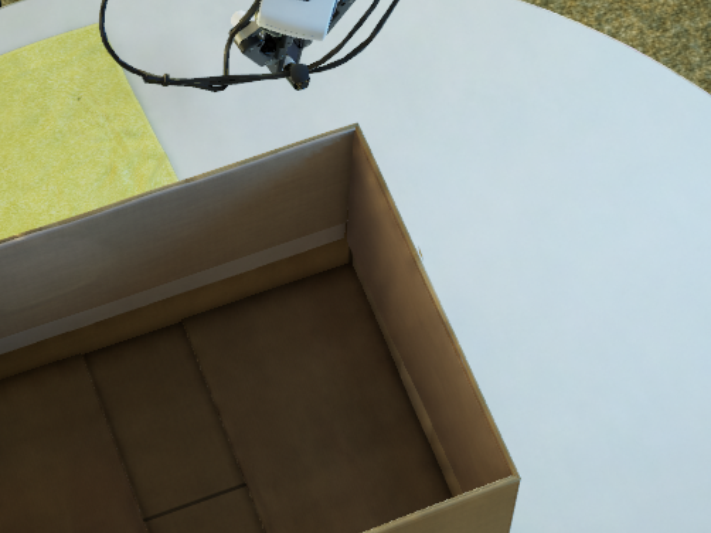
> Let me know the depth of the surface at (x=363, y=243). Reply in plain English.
Its depth is about 2.12 m.
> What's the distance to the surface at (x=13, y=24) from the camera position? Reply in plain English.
Estimated at 2.37 m.
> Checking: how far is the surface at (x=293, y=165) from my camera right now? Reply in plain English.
Close to 2.03 m.
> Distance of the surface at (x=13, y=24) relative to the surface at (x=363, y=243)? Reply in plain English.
roughly 0.49 m
